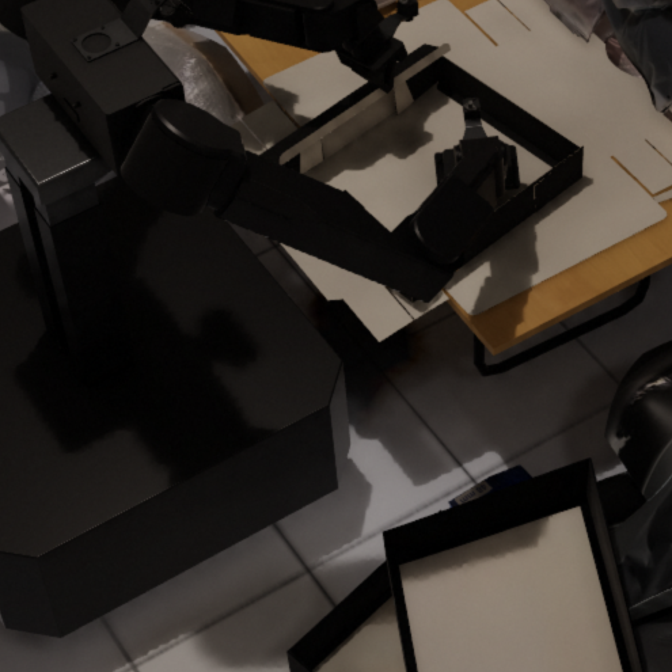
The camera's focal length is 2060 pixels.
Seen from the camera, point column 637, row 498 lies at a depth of 3.10 m.
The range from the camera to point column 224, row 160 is 2.64 m.
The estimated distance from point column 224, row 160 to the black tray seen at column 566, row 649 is 0.86 m.
